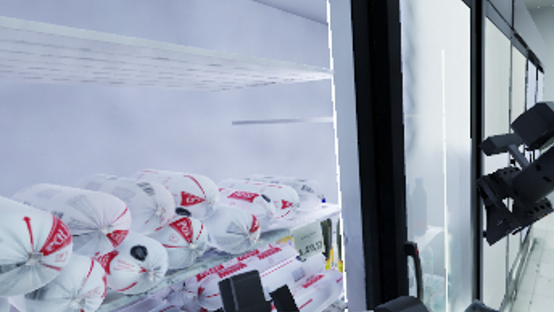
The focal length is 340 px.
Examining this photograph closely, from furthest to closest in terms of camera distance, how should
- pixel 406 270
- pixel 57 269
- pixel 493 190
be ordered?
1. pixel 406 270
2. pixel 493 190
3. pixel 57 269

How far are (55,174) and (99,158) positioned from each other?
8.9 cm

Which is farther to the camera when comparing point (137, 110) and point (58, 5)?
point (137, 110)

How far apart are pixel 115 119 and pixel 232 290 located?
0.64 meters

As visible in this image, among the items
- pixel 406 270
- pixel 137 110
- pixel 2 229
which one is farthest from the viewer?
pixel 137 110

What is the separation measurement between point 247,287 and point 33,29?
1.165 ft

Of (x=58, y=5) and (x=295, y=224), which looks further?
(x=58, y=5)

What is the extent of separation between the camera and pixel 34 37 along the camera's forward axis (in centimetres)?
41.0

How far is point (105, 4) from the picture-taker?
3.024 feet

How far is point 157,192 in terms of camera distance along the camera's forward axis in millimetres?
500

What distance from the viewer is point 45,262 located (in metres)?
0.35

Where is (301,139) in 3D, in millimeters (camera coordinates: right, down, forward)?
(129, -66, 1402)

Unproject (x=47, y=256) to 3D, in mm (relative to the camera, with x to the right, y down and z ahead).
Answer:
(-194, 91, 348)

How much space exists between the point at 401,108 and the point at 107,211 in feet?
1.88

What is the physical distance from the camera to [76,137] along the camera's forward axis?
0.88 metres

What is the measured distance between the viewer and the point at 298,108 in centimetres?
138.6

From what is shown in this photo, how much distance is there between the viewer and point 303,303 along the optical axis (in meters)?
0.71

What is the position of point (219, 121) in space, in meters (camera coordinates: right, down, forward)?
(-0.155, -0.106, 1.137)

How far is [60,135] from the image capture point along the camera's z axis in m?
0.86

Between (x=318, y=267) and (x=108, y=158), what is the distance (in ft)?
1.89

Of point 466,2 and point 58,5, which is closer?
point 58,5

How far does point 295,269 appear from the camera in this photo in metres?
0.77

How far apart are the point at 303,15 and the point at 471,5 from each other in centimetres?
63.2
